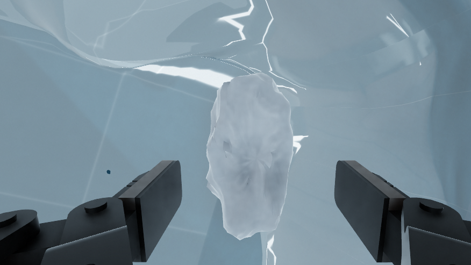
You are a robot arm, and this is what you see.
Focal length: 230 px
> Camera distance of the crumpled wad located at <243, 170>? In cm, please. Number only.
11.7
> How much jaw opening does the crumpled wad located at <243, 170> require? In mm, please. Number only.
48
